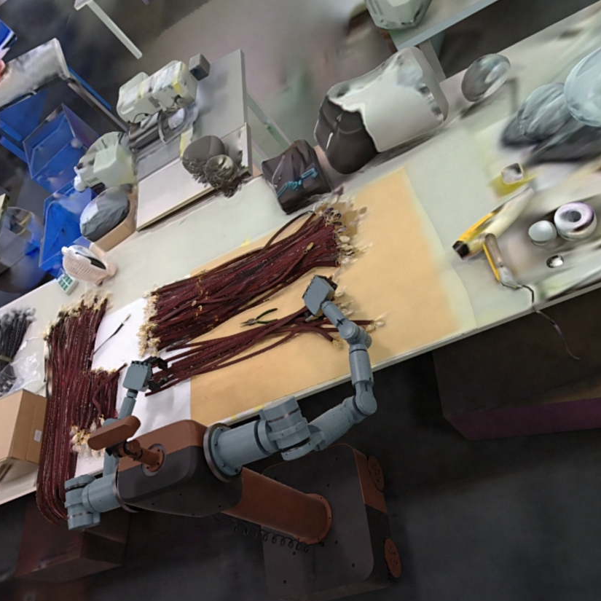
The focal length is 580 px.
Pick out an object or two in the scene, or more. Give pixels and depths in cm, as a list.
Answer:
- crumpled clear film [34, 371]: 288.4 cm
- brown cardboard box [1, 444]: 253.1 cm
- long maroon strap [197, 372]: 232.7 cm

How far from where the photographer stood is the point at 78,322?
2.905m

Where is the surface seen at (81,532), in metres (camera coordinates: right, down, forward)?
(-1.091, 1.153, 2.892)

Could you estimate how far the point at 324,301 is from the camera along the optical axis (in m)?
1.958

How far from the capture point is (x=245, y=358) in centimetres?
224.4

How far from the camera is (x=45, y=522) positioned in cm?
305.6

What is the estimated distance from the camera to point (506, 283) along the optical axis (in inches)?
70.82

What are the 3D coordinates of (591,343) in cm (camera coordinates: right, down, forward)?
(100.7, 14.9, 202.6)

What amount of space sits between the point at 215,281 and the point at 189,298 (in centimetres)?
13.5

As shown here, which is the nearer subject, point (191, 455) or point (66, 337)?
point (191, 455)

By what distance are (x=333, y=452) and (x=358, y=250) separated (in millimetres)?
831

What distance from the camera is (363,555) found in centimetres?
212.6

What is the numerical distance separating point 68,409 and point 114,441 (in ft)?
4.001

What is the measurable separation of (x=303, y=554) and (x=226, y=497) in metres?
0.717

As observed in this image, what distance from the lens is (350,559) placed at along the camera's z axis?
7.033 ft

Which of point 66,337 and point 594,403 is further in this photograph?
point 66,337

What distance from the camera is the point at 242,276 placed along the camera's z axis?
94.61 inches

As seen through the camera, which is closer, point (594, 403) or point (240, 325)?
point (594, 403)
